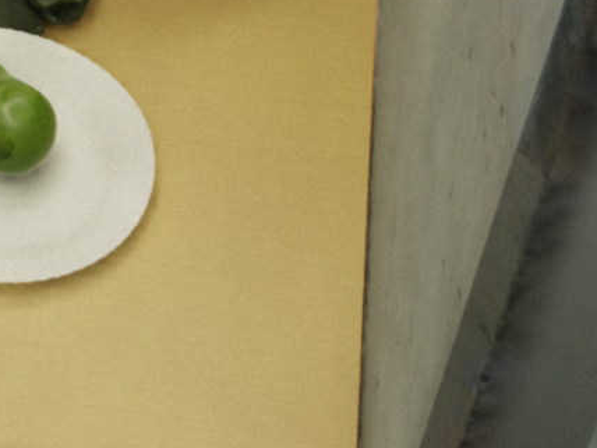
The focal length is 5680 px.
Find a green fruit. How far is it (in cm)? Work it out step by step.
Position in the image: (7, 140)
Edge pixels: (11, 75), (11, 174)
Apparent span = 174 − 75 = 99 px
Physical span ≈ 7.3 cm
Depth = focal length × physical span / apparent span = 5680 × 7.3 / 99 = 418.8 cm
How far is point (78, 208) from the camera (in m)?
4.08
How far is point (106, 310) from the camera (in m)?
4.03
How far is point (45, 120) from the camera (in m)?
4.05
